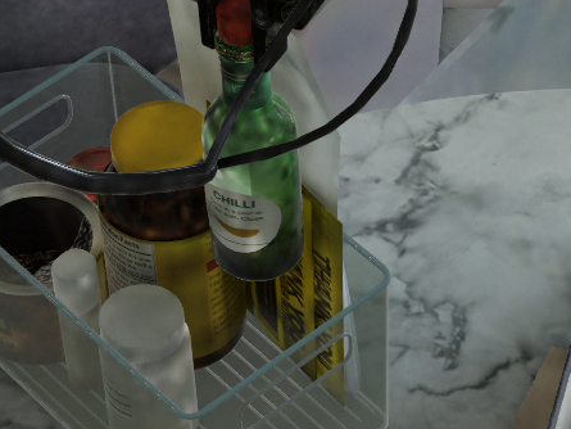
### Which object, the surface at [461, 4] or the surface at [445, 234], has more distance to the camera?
the surface at [461, 4]

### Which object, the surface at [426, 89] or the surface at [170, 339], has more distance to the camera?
the surface at [426, 89]

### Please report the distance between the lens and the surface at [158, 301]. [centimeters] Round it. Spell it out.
one hundred sixty-three centimetres

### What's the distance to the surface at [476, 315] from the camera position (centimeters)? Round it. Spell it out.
one hundred seventy-four centimetres

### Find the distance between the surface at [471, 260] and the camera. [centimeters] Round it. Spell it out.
one hundred seventy-seven centimetres

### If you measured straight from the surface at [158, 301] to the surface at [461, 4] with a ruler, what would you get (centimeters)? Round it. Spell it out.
one hundred forty-one centimetres

